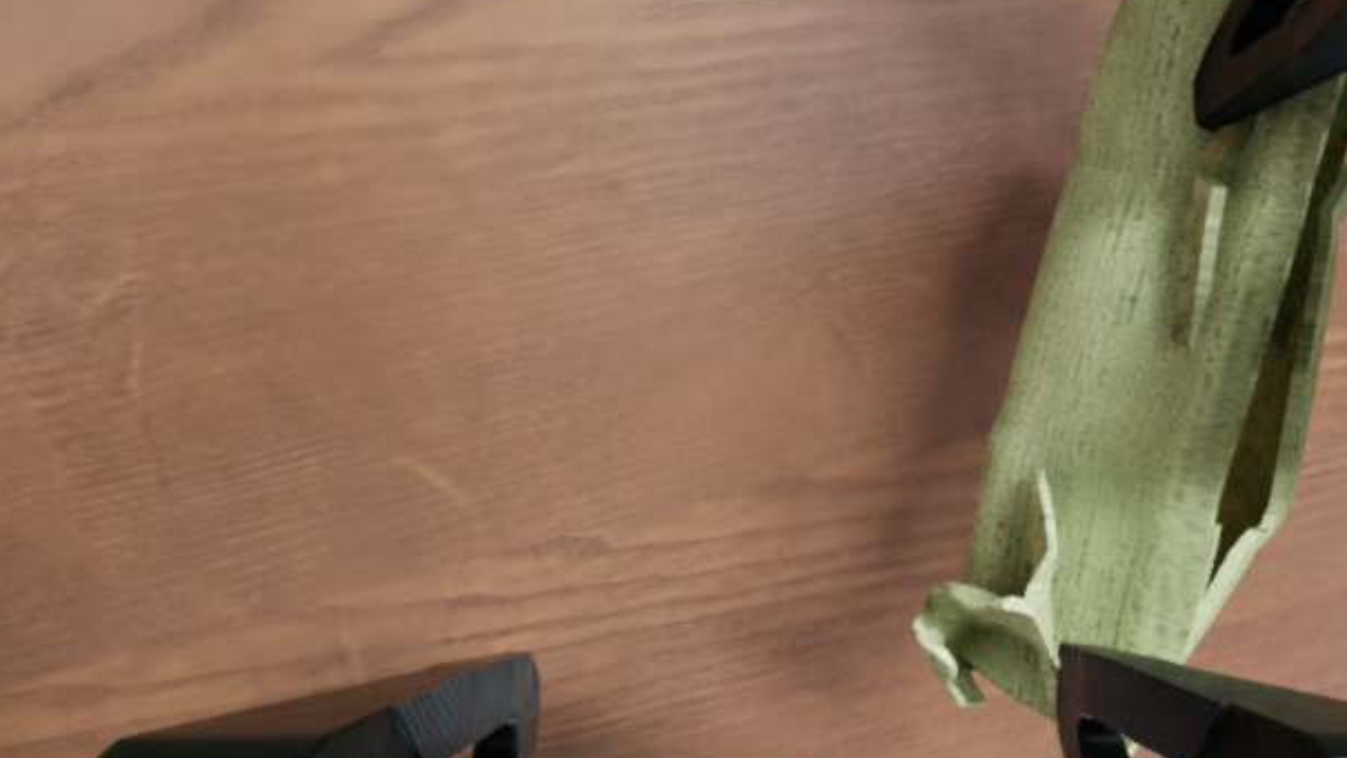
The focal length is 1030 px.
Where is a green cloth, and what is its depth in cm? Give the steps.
Pixel: (1161, 254)
Endpoints: (1040, 268), (1320, 360)
Span in pixels = sqrt((1320 - 1040)^2 + (360 - 268)^2) = 295 px
Physical span ≈ 6.8 cm
Depth = focal length * physical span / span in pixels = 1030 * 6.8 / 295 = 23.7 cm
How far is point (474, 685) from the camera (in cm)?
14.1
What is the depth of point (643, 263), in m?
0.36
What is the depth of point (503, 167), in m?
0.34
